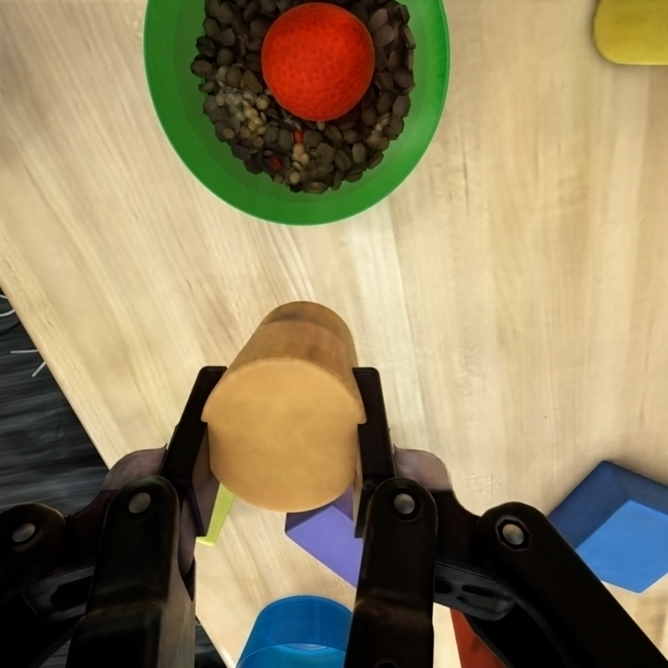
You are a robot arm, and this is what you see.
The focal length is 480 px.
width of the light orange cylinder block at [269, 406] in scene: 3.6 cm
